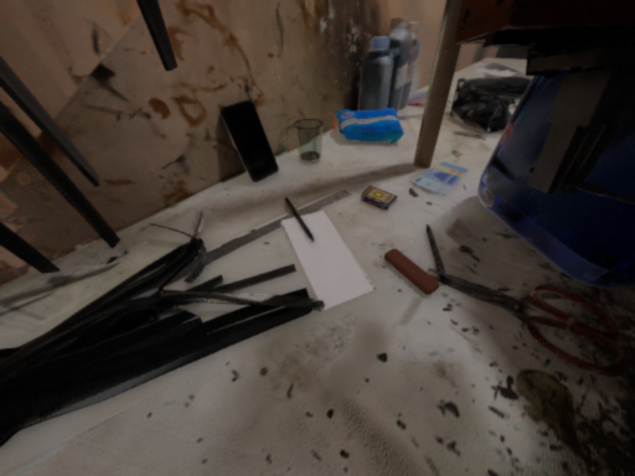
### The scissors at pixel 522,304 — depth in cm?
Looks like 27.7 cm.

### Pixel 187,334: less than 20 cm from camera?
No

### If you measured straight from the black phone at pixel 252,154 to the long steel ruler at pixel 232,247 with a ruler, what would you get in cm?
Looks like 23.0 cm.

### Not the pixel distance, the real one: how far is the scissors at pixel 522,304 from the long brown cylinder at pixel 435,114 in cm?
37.0 cm

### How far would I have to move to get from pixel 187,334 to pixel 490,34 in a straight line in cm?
It's about 34.4 cm.

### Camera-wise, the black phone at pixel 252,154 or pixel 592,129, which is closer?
That's pixel 592,129.

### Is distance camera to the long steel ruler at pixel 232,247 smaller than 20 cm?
No

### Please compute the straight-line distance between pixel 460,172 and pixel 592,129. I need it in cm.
Just about 41.5 cm.

